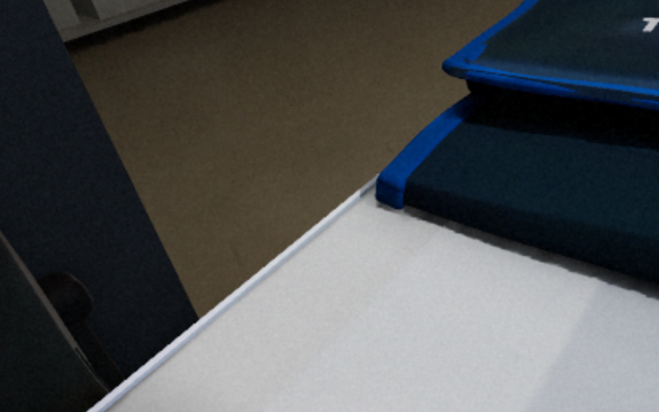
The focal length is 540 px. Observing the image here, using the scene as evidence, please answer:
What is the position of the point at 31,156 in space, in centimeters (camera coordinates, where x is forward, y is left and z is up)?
(61.3, 28.7, 5.0)

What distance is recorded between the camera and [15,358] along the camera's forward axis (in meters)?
0.428

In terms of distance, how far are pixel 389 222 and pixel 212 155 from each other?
159.4cm

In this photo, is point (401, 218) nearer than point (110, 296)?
Yes

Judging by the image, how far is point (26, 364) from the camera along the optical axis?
16.62 inches

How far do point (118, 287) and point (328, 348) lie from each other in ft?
2.113

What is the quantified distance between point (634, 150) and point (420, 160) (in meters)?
0.066

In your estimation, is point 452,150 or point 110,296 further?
point 110,296

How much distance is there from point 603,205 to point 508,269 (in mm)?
32

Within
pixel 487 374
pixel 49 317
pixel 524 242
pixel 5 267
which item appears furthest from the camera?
pixel 5 267

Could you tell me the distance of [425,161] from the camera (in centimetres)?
17.4

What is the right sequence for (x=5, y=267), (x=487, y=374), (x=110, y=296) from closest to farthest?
1. (x=487, y=374)
2. (x=5, y=267)
3. (x=110, y=296)

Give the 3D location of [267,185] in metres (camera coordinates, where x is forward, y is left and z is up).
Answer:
(1.545, 0.152, 0.057)

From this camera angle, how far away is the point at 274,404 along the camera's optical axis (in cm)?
13.3

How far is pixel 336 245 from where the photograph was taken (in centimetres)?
17.3

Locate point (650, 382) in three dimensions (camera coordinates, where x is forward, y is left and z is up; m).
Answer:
(0.114, -0.074, -0.041)

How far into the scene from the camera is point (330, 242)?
6.89 inches

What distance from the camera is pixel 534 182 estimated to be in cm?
15.0

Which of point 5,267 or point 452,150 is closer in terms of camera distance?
point 452,150

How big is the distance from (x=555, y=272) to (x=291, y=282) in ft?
0.250

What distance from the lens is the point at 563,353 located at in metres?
0.125

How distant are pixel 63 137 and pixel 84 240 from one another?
0.123 meters

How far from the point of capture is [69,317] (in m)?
0.654
